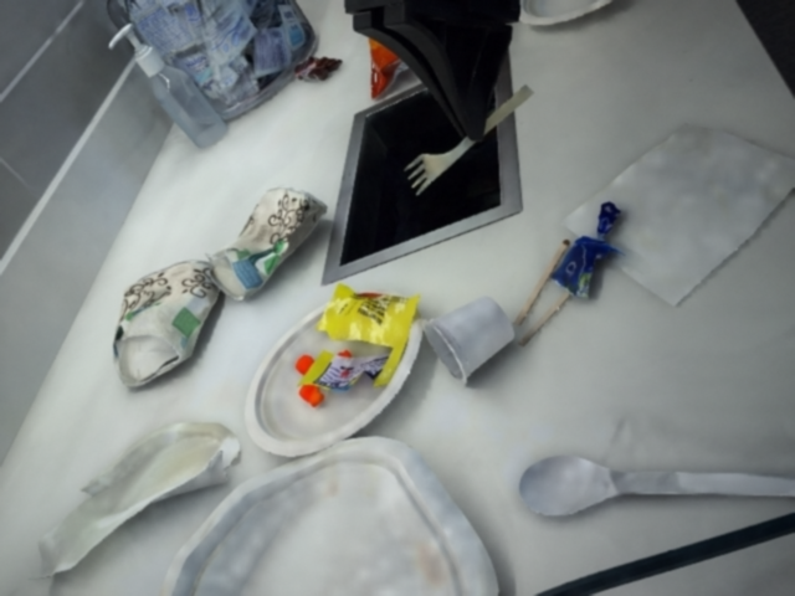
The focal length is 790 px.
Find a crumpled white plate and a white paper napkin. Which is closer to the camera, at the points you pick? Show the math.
Crumpled white plate: pixel (201, 465), depth ≈ 59.8 cm
White paper napkin: pixel (738, 180), depth ≈ 51.6 cm
Comparison: 51.6 < 59.8
Closer to the camera: white paper napkin
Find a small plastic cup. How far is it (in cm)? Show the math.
Pixel: (467, 350)
Edges: (453, 310), (489, 358)
Size in pixels = √((489 − 453)² + (358 − 310)²) = 60 px
True size ≈ 3.9 cm
Distance = focal length × true size / size in pixels = 790 × 3.9 / 60 = 51.4 cm
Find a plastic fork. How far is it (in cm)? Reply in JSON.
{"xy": [440, 162], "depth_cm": 54.6}
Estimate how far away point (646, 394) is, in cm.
44.4
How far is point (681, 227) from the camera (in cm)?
51.4
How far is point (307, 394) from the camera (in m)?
0.583
